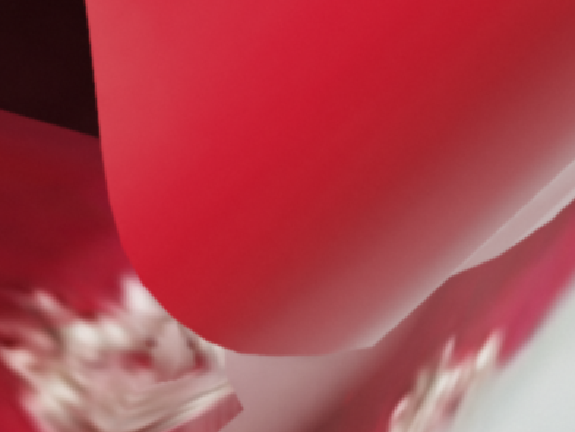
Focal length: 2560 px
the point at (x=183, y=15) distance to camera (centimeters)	35.9
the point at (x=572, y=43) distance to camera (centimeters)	30.1
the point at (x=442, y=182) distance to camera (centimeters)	33.3
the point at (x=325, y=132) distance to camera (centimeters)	33.1
